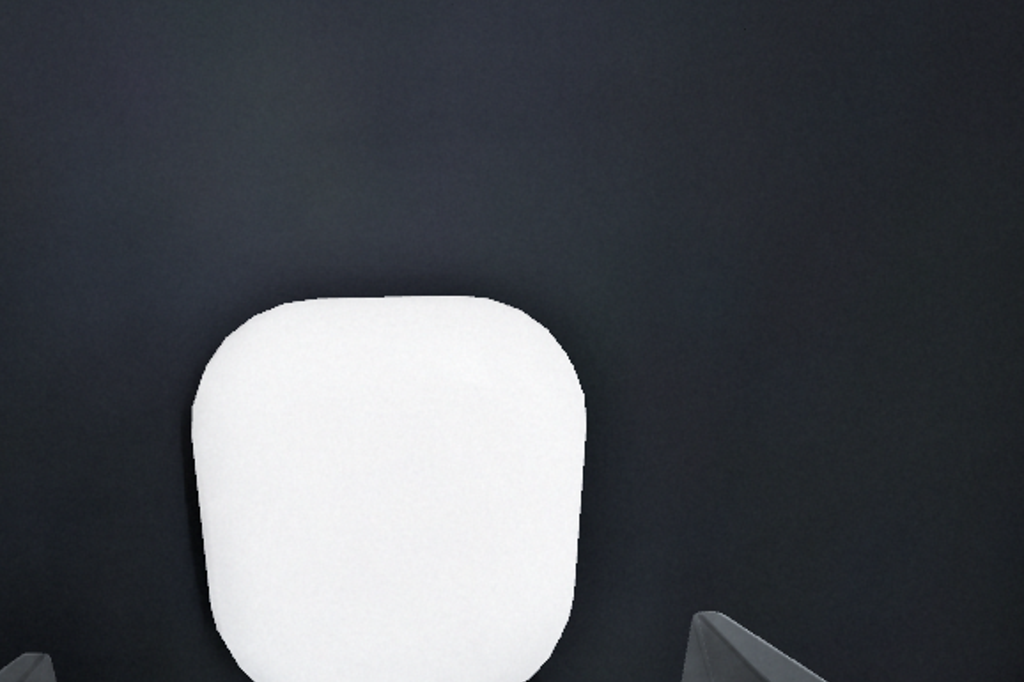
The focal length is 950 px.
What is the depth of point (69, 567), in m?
0.147
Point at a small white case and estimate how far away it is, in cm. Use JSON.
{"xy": [372, 573], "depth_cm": 12.4}
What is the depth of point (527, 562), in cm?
12.4
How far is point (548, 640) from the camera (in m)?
0.132
